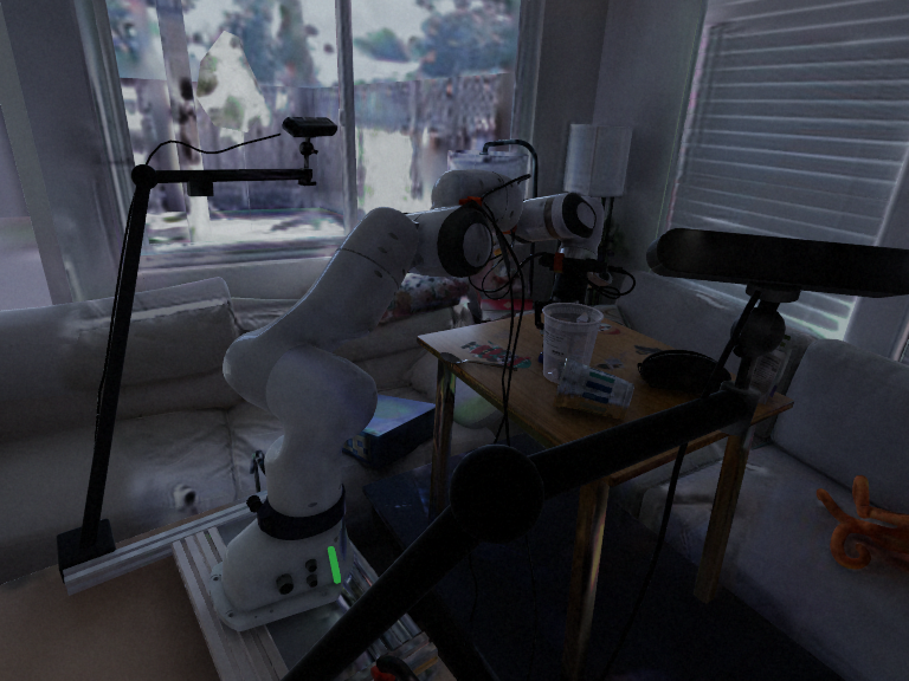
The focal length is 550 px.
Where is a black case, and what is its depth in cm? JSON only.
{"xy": [675, 375], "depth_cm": 104.5}
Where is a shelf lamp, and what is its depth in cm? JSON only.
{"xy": [603, 163], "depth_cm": 262.9}
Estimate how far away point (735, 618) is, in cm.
123.3
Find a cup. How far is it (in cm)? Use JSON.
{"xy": [584, 386], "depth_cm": 94.6}
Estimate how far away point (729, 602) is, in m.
1.275
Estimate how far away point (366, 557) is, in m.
1.874
